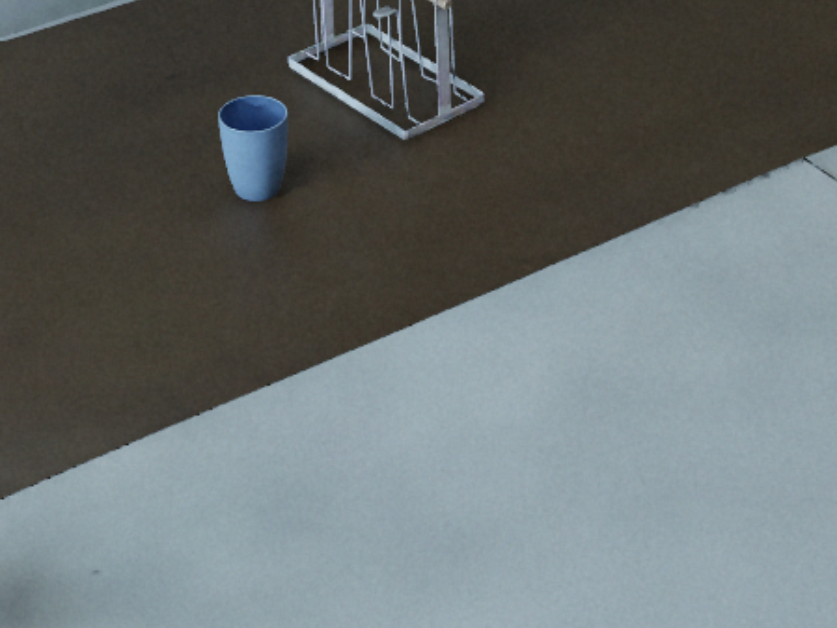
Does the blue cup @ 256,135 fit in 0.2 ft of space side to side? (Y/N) N
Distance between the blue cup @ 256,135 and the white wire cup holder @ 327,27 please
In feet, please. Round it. 1 ft
